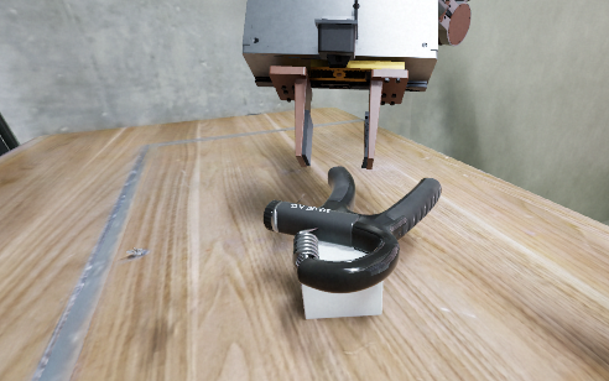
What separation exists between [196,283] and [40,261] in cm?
16.3

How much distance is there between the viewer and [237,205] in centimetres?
39.0

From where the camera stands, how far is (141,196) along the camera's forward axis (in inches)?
17.49

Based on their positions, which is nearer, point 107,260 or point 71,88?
point 107,260

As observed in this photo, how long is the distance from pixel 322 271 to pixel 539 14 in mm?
1413

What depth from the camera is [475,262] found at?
242mm

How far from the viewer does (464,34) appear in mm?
527

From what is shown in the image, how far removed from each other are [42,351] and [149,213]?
19.0 centimetres

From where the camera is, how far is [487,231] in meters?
0.282

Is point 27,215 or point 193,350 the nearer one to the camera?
point 193,350

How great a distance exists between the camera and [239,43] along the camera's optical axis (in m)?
0.862

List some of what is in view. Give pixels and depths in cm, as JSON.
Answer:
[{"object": "black grip strengthener", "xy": [394, 224], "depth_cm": 18.7}]

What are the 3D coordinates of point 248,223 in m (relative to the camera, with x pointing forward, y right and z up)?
(0.348, -0.056, -0.038)

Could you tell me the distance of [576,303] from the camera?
189 millimetres

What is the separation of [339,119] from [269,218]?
0.634m

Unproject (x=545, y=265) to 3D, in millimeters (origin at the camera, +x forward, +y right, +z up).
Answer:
(228, 206, -64)

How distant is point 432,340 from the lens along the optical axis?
0.181m

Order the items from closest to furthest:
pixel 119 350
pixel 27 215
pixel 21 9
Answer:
pixel 119 350
pixel 27 215
pixel 21 9
